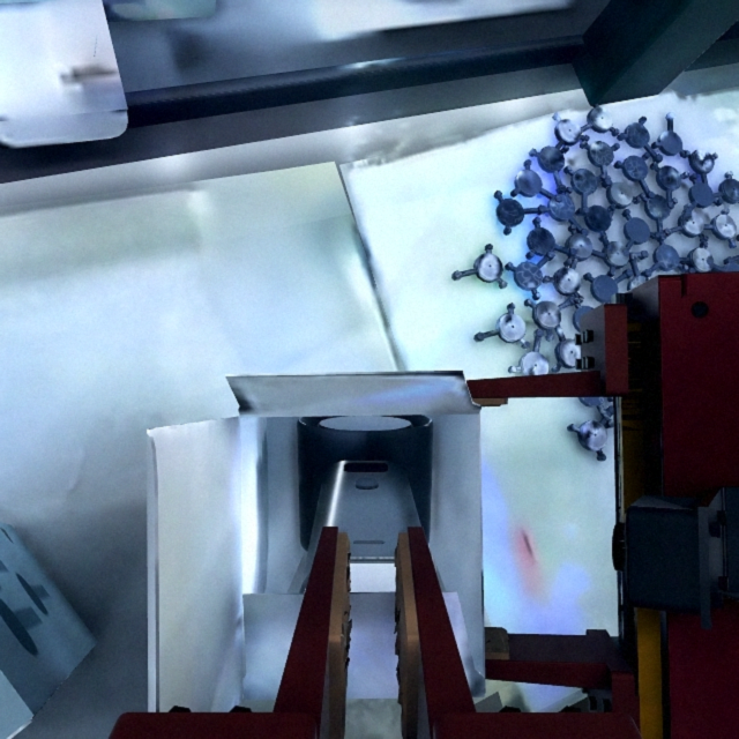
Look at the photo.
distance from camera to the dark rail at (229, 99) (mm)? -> 413 millimetres
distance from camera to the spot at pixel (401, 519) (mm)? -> 212 millimetres
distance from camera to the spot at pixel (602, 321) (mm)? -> 201 millimetres
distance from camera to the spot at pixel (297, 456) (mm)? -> 308 millimetres
